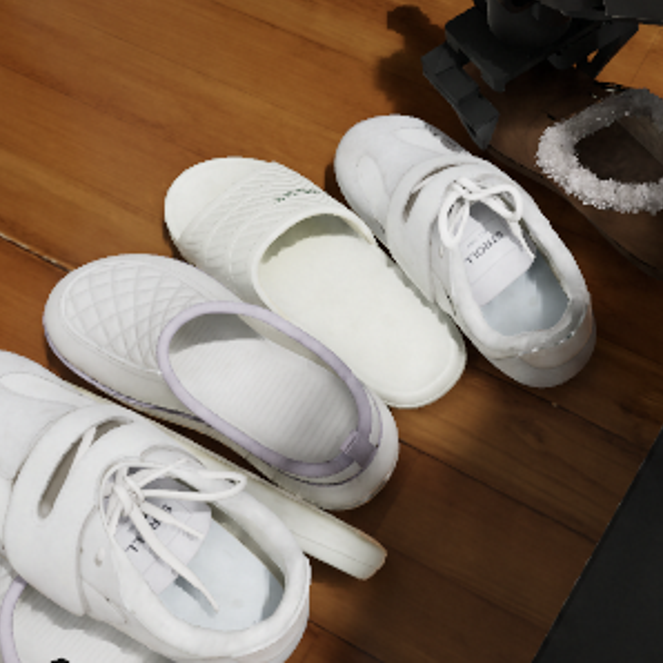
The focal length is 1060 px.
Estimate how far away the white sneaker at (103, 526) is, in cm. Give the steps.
Physical size ~ 10.3 cm
Edge pixels: (59, 604), (159, 430)
Size in the image = sqrt((159 - 59)**2 + (604 - 430)**2) = 201 px
Depth = focal length * physical size / size in the image = 1060 * 10.3 / 201 = 54.3 cm
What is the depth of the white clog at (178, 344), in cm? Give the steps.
Physical size ~ 26.2 cm
Edge pixels: (60, 280), (395, 463)
Size in the image = sqrt((395 - 60)**2 + (463 - 280)**2) = 382 px
Depth = focal length * physical size / size in the image = 1060 * 26.2 / 382 = 72.7 cm
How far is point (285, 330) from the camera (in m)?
0.69
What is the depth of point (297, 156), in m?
0.84
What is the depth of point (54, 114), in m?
0.88
